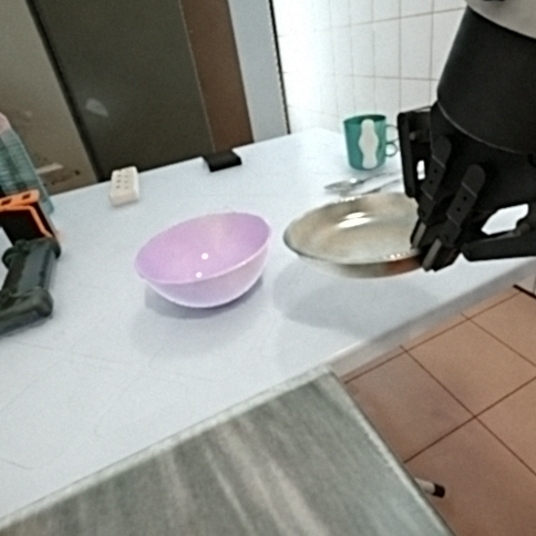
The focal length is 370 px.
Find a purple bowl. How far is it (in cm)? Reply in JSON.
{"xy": [236, 258], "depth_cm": 48.0}
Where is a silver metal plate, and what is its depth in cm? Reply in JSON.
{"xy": [371, 225], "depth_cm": 40.8}
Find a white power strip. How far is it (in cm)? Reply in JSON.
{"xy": [121, 181], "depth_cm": 82.4}
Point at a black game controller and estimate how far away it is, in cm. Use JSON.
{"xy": [18, 295], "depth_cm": 43.8}
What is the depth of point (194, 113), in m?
1.273
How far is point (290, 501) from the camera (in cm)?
23.9
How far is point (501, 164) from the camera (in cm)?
19.1
